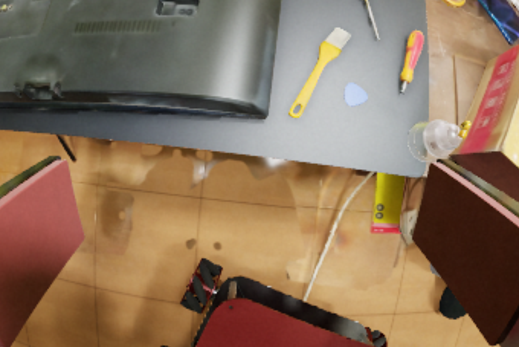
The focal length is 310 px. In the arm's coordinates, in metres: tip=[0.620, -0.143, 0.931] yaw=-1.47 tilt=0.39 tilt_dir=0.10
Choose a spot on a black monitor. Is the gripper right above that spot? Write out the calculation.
Black monitor: at (124, 110)
Going straight down, the gripper lands at: (248, 180)
Offset right in the image: about -0.144 m
Offset up in the image: about 0.084 m
Image right, in the arm's axes = (cos(yaw), sin(yaw)) = (cos(-1.47), sin(-1.47)) = (0.101, -0.995)
Image up, in the arm's axes = (-sin(yaw), cos(yaw)) = (0.995, 0.101)
Move = offset right * image right + offset up * image up = -0.144 * (0.101, -0.995) + 0.084 * (0.995, 0.101) = (0.069, 0.152) m
Goal = tip + move = (0.620, -0.143) + (0.069, 0.152) = (0.689, 0.009) m
Distance to move = sqrt(0.069^2 + 0.152^2) = 0.167 m
Lined up (within 0.02 m)? 0.167 >= 0.02, so no
